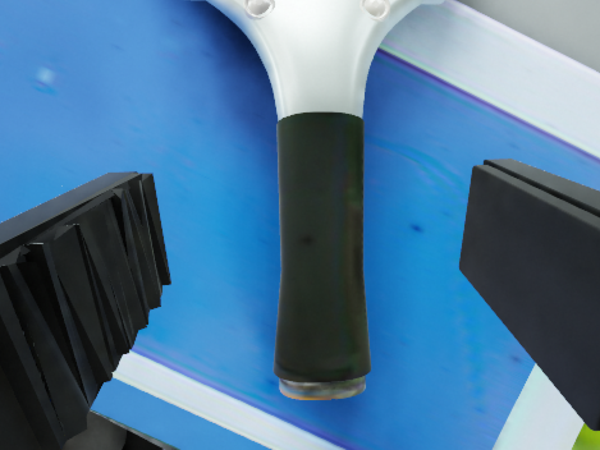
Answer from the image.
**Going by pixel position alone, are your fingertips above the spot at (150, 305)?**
Yes.

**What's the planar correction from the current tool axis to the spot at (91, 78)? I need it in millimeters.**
left 81 and up 32

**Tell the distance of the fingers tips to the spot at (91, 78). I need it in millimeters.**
111

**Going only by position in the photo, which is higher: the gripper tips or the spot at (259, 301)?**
The gripper tips.

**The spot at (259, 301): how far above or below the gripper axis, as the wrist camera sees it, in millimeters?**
down 47

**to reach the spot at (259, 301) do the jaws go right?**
No.

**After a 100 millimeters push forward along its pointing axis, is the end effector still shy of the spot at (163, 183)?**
No.

